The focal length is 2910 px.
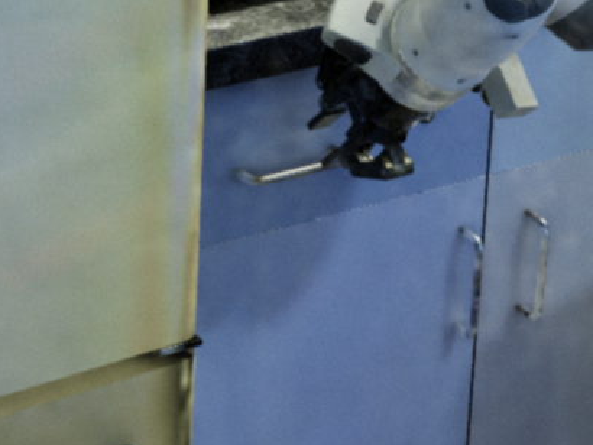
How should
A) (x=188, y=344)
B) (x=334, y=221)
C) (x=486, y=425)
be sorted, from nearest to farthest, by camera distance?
(x=188, y=344), (x=334, y=221), (x=486, y=425)

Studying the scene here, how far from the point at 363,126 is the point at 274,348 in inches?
12.17

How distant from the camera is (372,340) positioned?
8.944 feet

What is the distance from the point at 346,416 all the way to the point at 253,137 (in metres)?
0.333

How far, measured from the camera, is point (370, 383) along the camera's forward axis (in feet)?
9.011

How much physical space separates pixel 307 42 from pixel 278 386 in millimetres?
346

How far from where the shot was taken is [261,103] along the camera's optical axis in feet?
8.335

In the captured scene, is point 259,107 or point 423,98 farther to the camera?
point 259,107

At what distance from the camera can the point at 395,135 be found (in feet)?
7.936

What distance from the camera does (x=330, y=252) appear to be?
2654 millimetres

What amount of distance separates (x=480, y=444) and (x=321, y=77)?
1.763 feet

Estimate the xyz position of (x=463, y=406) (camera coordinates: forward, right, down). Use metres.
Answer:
(2.830, 0.162, 0.179)

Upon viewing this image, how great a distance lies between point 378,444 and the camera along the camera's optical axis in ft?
9.130

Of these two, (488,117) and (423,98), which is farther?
(488,117)

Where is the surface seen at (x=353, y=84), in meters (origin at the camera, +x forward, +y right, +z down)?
(2.396, 0.047, -0.114)

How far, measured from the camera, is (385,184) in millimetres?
2661

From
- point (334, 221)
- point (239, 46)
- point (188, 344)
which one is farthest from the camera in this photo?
point (334, 221)

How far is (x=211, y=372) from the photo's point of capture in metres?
2.626

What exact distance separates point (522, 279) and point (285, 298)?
28.3 cm

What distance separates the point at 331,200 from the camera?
8.631 feet

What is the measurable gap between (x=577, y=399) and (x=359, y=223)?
15.23 inches

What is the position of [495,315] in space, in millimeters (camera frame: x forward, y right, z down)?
(2808, 192, 90)

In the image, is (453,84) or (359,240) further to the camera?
(359,240)
